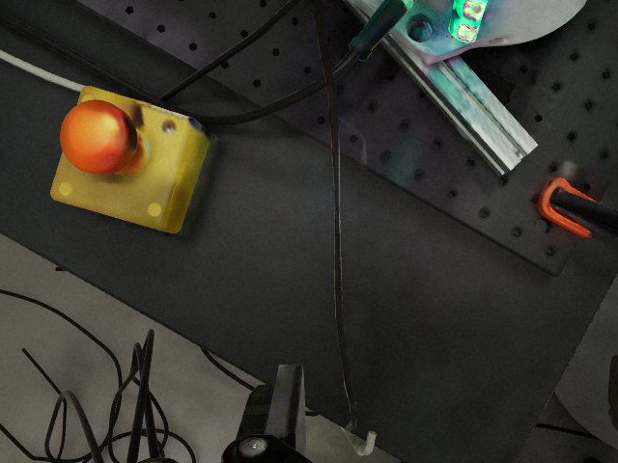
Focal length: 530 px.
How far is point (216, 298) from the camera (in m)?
0.362
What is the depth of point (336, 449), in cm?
108.6
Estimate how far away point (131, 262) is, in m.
0.363
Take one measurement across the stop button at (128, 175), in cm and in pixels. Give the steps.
Real span ≈ 7.0 cm
Edge pixels: (115, 217), (150, 105)
Span in the image = √((150 - 115)² + (217 - 105)²) = 117 px
